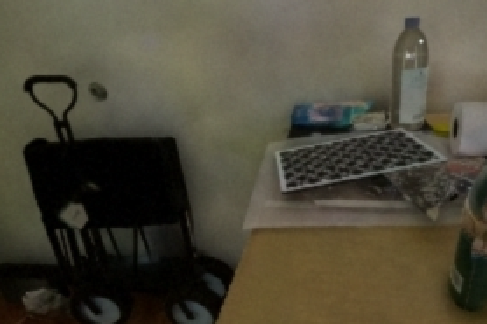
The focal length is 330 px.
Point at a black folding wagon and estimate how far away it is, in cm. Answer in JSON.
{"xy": [74, 197], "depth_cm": 104.5}
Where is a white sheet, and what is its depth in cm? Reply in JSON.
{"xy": [268, 197], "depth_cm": 60.4}
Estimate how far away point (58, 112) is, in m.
1.136
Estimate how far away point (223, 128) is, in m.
1.062
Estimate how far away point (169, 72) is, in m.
1.008
